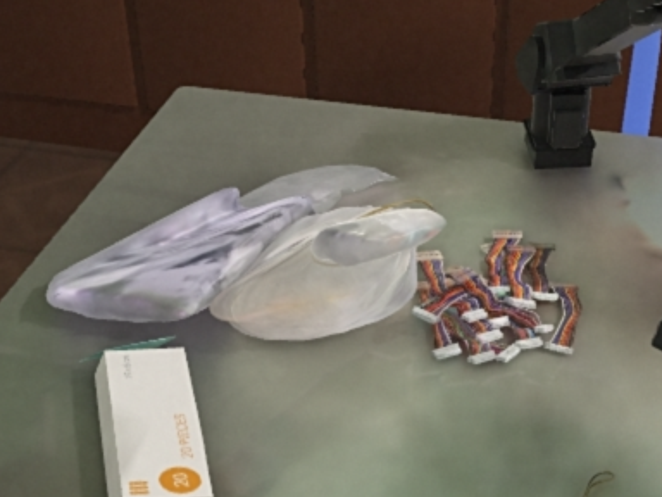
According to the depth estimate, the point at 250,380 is 104.5 centimeters from the camera.
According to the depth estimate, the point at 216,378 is 104.8 centimeters from the camera.
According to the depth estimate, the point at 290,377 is 104.7 centimeters from the camera.
